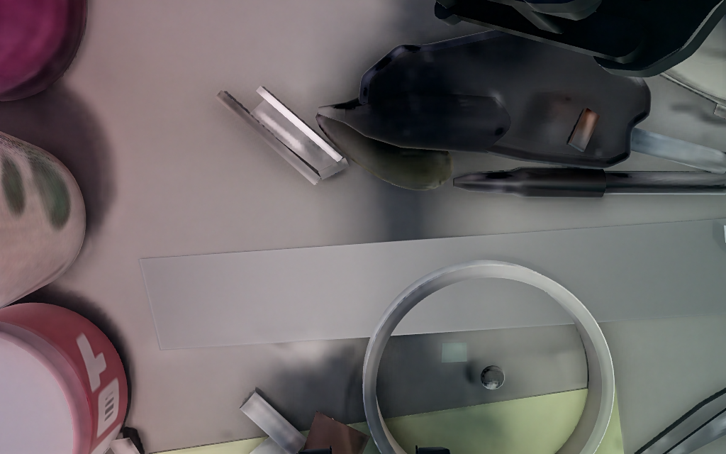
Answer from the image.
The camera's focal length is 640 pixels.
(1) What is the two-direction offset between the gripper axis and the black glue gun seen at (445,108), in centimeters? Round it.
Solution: To line the gripper up with the black glue gun seen at (445,108) in its own frame, it should move 3 cm right and 8 cm up.
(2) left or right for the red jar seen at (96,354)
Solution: Left, judging by the image.
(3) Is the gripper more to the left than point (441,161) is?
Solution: yes
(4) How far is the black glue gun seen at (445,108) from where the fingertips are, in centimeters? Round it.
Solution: 11 cm from the fingertips.
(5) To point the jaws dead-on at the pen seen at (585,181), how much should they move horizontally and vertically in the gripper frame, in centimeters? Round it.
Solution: You'd go 8 cm right and 6 cm up.
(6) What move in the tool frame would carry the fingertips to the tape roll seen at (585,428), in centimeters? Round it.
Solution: It's 8 cm right, 3 cm down and 5 cm forward in the gripper's frame.
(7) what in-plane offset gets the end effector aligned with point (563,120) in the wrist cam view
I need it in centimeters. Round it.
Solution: Shift it 6 cm right and 8 cm up.
